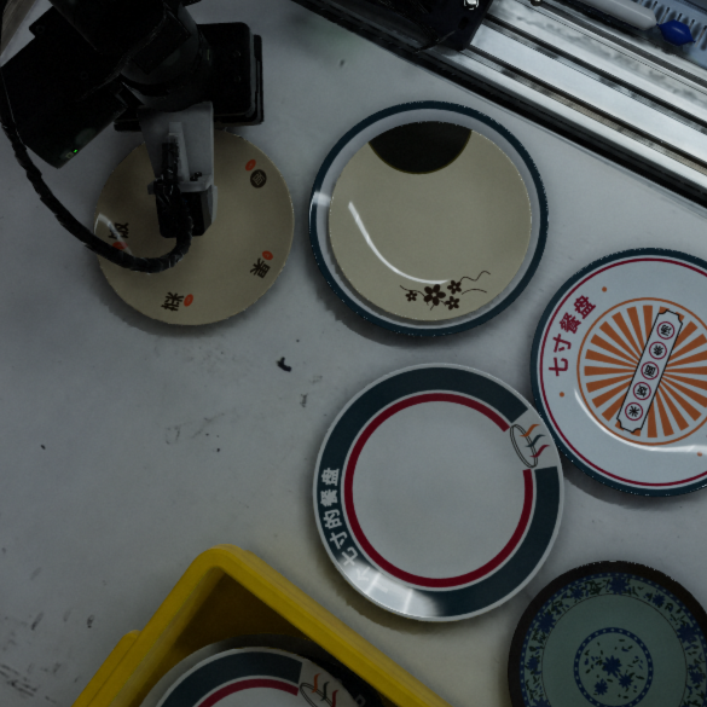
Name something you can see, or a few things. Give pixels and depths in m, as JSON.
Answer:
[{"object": "light yellow plate", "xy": [406, 193], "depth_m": 0.799}, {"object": "green patterned plate", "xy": [587, 654], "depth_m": 0.771}]

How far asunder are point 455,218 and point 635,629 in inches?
12.92

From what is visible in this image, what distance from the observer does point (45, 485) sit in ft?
2.704

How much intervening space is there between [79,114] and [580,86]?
1.276 ft

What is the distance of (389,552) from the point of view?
788mm

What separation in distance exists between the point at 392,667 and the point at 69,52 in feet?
1.433

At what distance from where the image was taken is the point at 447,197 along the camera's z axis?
796 millimetres

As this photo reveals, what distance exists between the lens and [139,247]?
82.1 centimetres

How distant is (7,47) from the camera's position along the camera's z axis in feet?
2.787

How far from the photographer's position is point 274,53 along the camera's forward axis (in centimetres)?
82.7

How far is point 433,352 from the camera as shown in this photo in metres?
0.800

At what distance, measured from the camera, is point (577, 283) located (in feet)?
2.539

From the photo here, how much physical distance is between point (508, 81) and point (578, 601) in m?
0.397

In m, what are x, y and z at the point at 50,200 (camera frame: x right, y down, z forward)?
(-0.156, -0.081, 0.553)

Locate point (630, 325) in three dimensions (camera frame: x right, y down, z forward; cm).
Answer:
(21.0, -2.1, 78.0)
